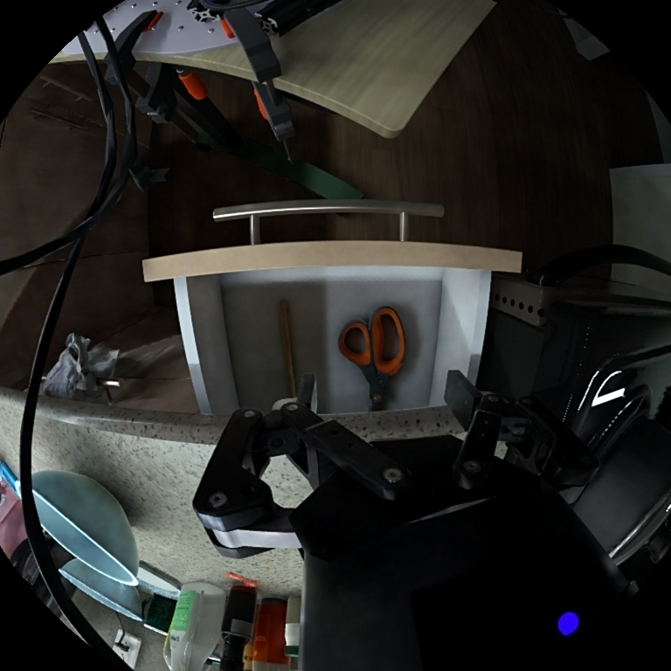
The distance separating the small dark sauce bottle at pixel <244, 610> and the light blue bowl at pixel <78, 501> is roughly 28 centimeters.
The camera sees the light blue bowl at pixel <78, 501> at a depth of 14 centimeters.
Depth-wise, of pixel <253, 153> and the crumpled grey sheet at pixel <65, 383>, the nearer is the crumpled grey sheet at pixel <65, 383>.
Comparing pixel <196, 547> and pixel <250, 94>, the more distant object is pixel <250, 94>.
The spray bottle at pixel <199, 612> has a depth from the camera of 22 centimeters.
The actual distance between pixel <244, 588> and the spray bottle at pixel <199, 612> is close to 9 centimeters.
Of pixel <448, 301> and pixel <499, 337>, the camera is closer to pixel <499, 337>.
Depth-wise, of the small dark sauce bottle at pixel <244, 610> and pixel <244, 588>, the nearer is the small dark sauce bottle at pixel <244, 610>.
